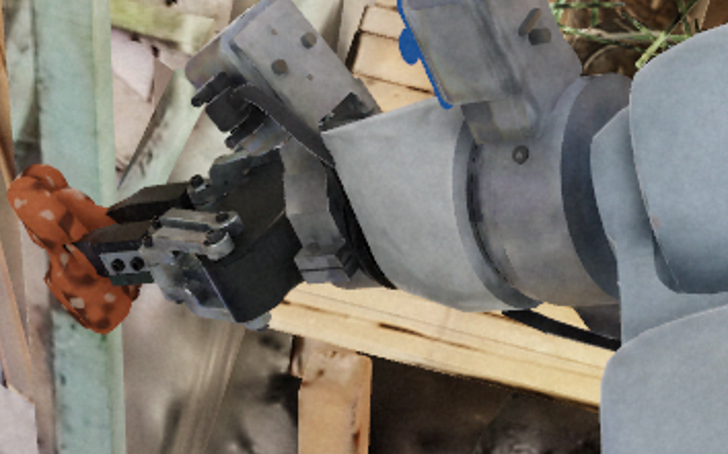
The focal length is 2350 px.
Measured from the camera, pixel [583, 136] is 0.750 m away.
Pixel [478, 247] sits 0.769 m from the camera.
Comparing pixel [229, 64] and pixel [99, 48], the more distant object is pixel [99, 48].
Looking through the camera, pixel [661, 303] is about 0.696 m away.
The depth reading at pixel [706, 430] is 0.639 m.
